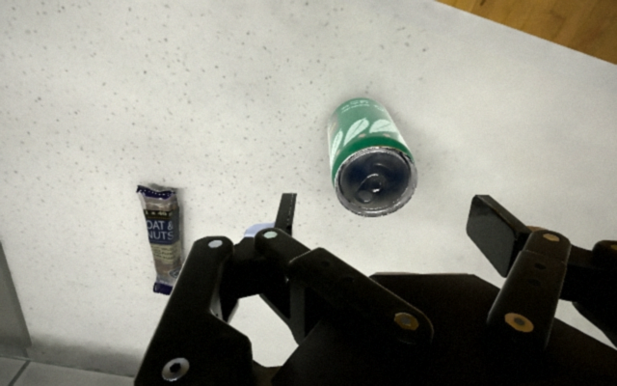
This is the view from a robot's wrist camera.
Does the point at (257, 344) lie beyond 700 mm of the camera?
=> Nope.
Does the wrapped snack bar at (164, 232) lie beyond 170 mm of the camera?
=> Yep.
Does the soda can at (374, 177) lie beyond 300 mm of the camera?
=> Nope.
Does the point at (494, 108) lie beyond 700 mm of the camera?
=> Nope.
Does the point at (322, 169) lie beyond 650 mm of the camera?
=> Nope.
